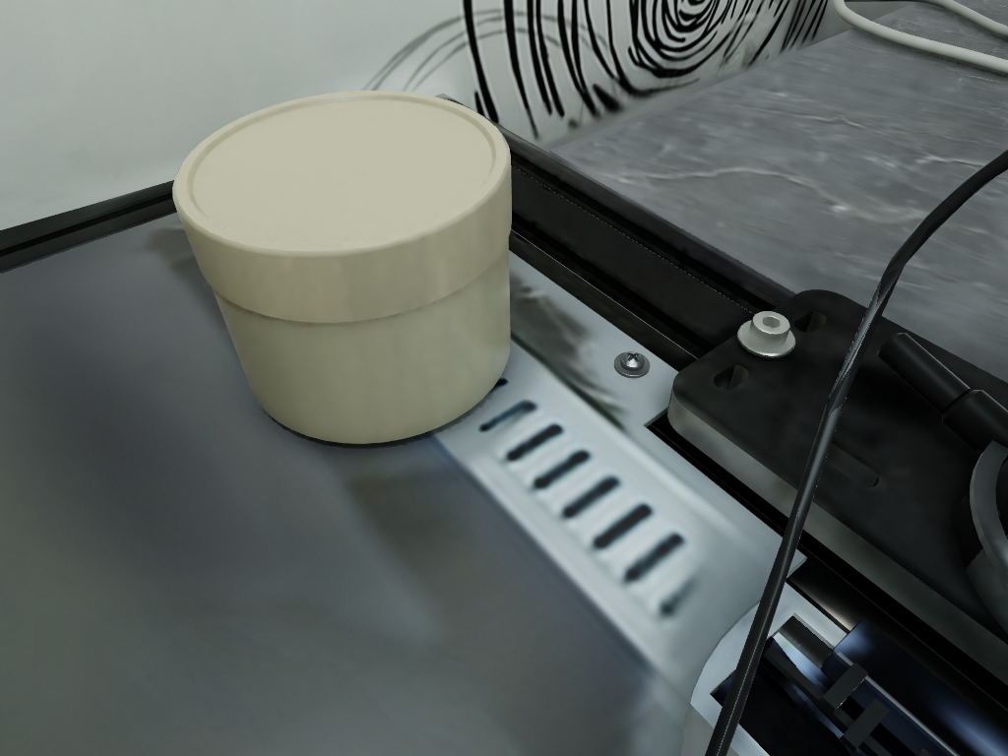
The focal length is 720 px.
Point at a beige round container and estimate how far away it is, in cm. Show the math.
Position in the image: (463, 343)
Edges: (244, 372), (509, 330)
Size in pixels = sqrt((509 - 244)^2 + (372 - 330)^2) = 268 px
Actual size: about 7.0 cm
Depth = focal length * actual size / size in pixels = 720 * 7.0 / 268 = 18.8 cm
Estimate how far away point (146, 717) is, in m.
0.14
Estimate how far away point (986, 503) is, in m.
0.14
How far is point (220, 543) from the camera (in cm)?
17.0
